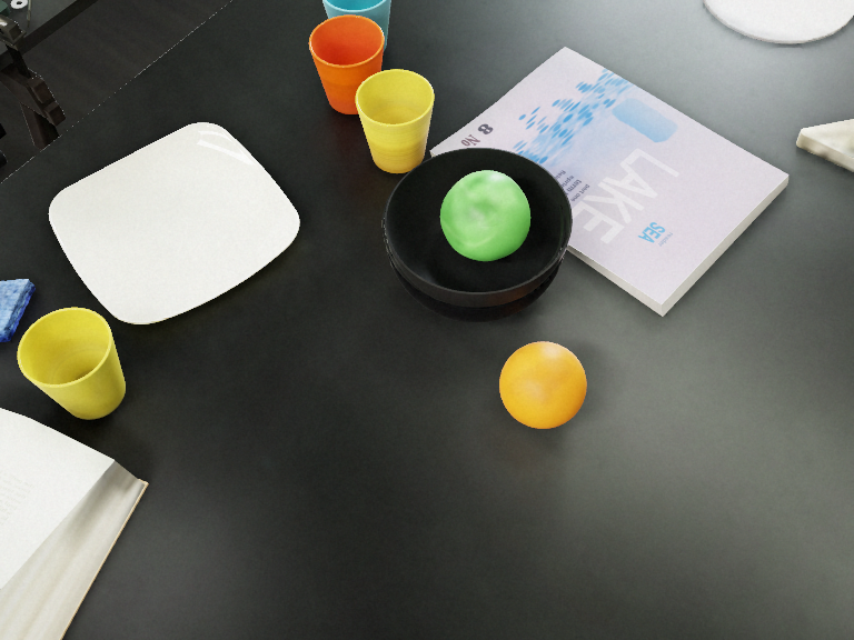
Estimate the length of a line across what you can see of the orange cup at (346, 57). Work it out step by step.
Actual size ≈ 10.2 cm
Edges: (346, 15), (346, 114)
Apparent size = 114 - 15 = 99 px
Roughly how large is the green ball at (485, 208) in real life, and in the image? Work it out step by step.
Actual size ≈ 7.9 cm
Edges: (485, 171), (485, 261)
Apparent size = 261 - 171 = 90 px
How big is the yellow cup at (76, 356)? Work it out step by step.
Actual size ≈ 10.0 cm
Edges: (34, 322), (124, 396)
Apparent size = sqrt((124 - 34)^2 + (396 - 322)^2) = 117 px
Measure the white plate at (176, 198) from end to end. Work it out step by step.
Actual size ≈ 21.1 cm
Edges: (79, 274), (269, 175)
Apparent size = sqrt((269 - 79)^2 + (274 - 175)^2) = 214 px
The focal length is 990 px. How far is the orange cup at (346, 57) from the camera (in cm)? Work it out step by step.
Depth = focal length * actual size / apparent size = 990 * 10.2 / 99 = 102.0 cm
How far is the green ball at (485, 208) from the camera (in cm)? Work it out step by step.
Depth = focal length * actual size / apparent size = 990 * 7.9 / 90 = 86.9 cm
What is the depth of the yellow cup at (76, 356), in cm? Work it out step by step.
Depth = focal length * actual size / apparent size = 990 * 10.0 / 117 = 84.6 cm
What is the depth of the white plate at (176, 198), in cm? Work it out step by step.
Depth = focal length * actual size / apparent size = 990 * 21.1 / 214 = 97.6 cm
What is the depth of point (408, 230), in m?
0.925
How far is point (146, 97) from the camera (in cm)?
109.7
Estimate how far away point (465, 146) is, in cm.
103.6
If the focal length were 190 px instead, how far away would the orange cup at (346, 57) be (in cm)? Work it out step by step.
Depth = focal length * actual size / apparent size = 190 * 10.2 / 99 = 19.6 cm
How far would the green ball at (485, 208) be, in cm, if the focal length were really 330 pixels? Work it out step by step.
Depth = focal length * actual size / apparent size = 330 * 7.9 / 90 = 29.0 cm
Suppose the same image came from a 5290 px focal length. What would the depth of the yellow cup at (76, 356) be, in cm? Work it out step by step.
Depth = focal length * actual size / apparent size = 5290 * 10.0 / 117 = 452.1 cm
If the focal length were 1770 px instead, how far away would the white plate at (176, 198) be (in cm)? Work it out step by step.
Depth = focal length * actual size / apparent size = 1770 * 21.1 / 214 = 174.5 cm
